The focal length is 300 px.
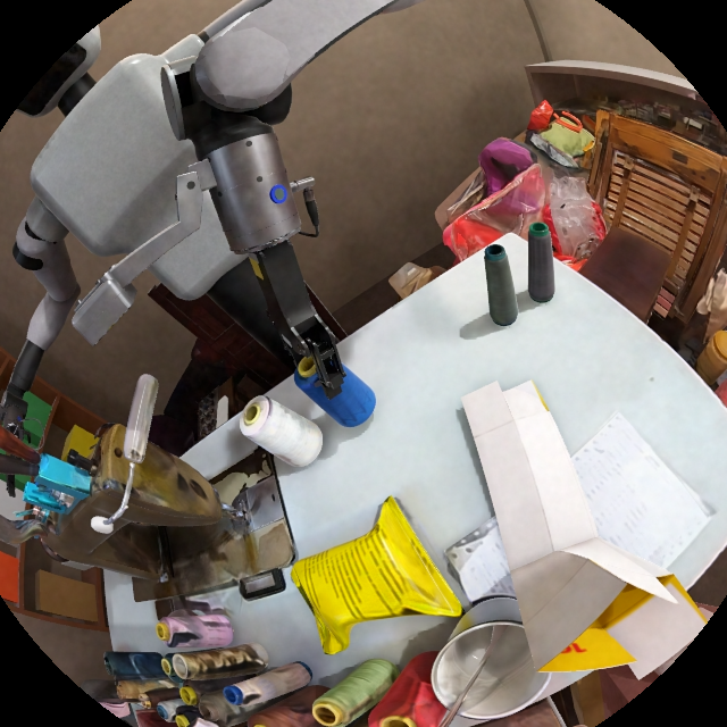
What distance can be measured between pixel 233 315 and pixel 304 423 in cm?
27.2

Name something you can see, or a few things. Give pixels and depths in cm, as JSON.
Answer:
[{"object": "yellow packet", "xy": [349, 581], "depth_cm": 21.5}, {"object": "white printed paper sheets", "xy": [634, 479], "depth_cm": 18.3}, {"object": "pink thread cone", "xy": [200, 626], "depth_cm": 22.3}, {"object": "white thread cone", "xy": [302, 448], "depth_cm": 33.4}, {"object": "sewing machine", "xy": [165, 493], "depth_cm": 23.1}, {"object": "white machine lamp", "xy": [136, 440], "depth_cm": 20.2}]

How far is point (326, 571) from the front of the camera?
0.231m

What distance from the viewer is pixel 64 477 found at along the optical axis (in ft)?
0.524

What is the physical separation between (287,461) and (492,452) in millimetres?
235

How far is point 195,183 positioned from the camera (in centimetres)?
14.1

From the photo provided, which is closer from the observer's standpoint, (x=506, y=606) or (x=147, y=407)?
(x=506, y=606)

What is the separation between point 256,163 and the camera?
5.81 inches

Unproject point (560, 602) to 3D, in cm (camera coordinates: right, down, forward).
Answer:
(8.6, 10.5, 7.9)

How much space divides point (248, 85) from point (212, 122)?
0.119 ft

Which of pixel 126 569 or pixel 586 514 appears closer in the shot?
pixel 586 514

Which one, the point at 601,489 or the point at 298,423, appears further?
the point at 298,423

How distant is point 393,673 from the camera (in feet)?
0.546

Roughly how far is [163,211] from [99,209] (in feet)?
0.319

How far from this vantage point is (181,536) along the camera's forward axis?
0.384 meters

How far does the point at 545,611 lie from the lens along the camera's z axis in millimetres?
82

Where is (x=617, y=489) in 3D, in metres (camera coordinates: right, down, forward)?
(0.238, 0.118, 0.188)

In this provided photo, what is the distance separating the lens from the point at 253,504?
1.188 ft
